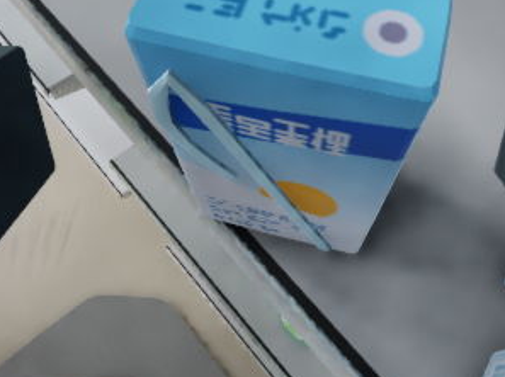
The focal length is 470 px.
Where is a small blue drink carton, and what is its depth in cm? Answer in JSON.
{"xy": [312, 31], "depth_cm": 7.5}
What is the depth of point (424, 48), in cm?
7.3
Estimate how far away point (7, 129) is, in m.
0.066
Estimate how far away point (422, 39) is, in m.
0.074
